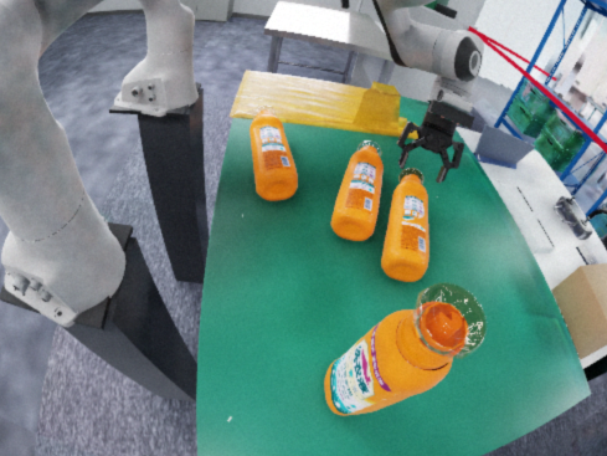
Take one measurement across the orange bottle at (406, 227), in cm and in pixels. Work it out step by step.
Actual size: about 8.0 cm
Opposite edges: (388, 224), (428, 231)
Size in the image = sqrt((428 - 388)^2 + (231 - 224)^2) = 41 px
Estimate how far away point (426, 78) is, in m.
1.828
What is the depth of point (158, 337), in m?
0.521
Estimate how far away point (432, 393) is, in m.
0.427
